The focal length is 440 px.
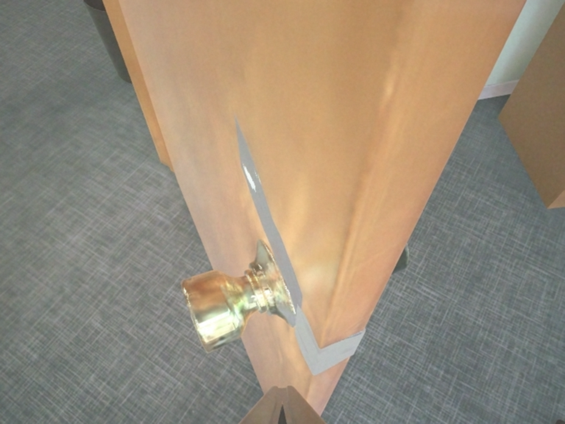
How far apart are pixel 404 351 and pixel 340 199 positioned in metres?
1.171

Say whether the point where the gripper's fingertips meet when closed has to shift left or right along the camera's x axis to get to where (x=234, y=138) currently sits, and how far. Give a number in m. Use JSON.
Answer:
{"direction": "left", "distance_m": 0.030}

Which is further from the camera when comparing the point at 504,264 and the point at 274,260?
the point at 504,264

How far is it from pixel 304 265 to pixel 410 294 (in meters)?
1.150

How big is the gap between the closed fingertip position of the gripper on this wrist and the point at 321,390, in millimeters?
313

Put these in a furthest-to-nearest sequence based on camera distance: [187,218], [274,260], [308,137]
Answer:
[187,218] > [274,260] > [308,137]

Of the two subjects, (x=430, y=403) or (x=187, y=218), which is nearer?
(x=430, y=403)

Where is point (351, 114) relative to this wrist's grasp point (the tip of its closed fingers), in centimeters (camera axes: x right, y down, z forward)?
(1.8, -7.3, 0.3)

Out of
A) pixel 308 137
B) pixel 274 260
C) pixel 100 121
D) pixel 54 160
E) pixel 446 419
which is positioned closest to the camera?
pixel 308 137

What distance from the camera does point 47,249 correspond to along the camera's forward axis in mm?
1368

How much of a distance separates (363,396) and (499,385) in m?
0.363

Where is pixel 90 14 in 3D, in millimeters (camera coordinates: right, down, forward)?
(-668, -689, 1539)

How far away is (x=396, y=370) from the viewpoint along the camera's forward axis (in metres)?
1.177

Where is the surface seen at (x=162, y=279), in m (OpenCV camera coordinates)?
(-0.359, 0.201, 1.317)

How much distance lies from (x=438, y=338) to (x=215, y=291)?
1091 mm

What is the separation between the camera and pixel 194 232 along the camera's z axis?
1.404m

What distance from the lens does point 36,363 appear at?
1.184 meters

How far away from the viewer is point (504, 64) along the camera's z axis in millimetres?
1610

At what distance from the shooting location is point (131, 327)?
1238 mm

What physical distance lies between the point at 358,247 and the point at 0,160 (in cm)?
174.3

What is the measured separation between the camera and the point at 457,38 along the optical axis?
91 mm

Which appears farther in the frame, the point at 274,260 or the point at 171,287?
the point at 171,287

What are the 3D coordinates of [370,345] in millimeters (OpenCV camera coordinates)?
(242, 367, 1213)

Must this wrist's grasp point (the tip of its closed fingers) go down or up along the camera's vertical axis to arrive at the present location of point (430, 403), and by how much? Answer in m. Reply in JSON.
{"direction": "down", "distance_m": 0.445}

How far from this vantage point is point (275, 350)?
1.653 feet

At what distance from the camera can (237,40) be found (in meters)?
0.191

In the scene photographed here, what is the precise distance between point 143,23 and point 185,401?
3.019 feet
